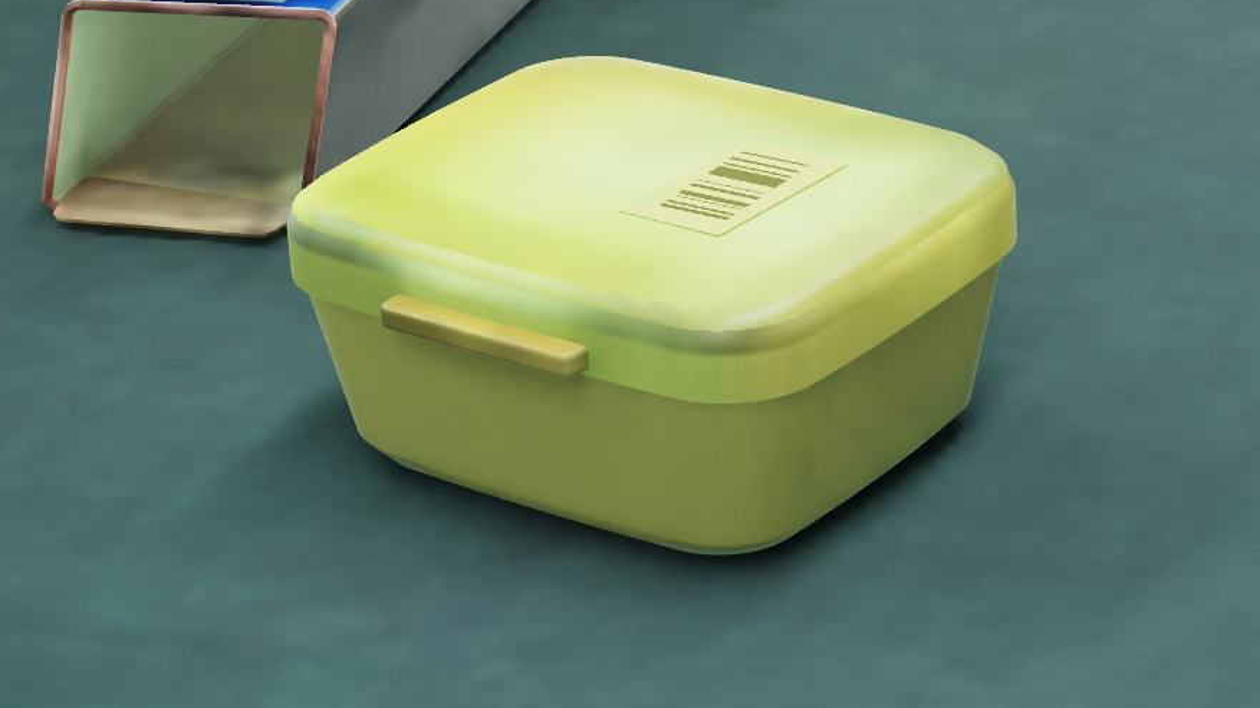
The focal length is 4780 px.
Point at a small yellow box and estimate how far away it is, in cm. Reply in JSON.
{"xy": [561, 219], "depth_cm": 69.8}
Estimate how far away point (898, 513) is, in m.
0.707
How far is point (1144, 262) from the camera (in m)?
0.783
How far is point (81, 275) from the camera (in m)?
0.801
